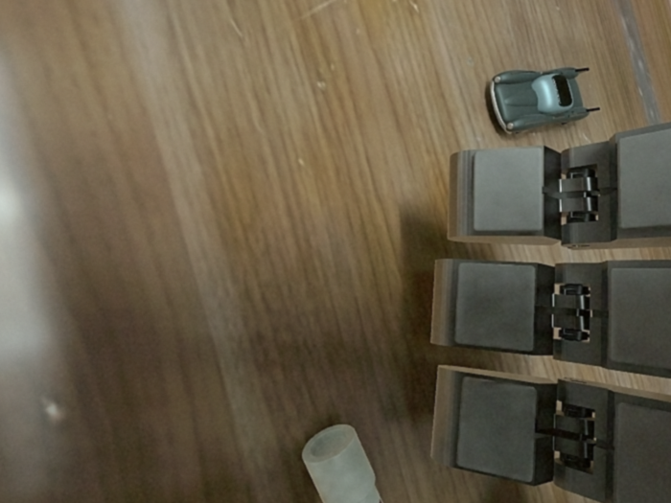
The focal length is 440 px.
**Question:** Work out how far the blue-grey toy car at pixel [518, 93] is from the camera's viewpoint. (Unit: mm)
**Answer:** Seen from the camera, the blue-grey toy car at pixel [518, 93] lies at a depth of 222 millimetres.

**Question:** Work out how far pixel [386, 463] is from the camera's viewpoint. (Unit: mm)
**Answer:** Seen from the camera, pixel [386, 463] lies at a depth of 166 millimetres.

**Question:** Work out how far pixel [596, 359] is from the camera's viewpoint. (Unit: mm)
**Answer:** Seen from the camera, pixel [596, 359] lies at a depth of 133 millimetres.

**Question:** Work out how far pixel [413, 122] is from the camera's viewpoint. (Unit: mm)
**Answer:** Seen from the camera, pixel [413, 122] lies at a depth of 195 millimetres.

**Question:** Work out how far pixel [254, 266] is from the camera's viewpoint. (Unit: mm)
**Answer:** Seen from the camera, pixel [254, 266] lies at a depth of 147 millimetres.

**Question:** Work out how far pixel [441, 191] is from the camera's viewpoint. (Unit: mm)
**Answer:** Seen from the camera, pixel [441, 191] lies at a depth of 199 millimetres.

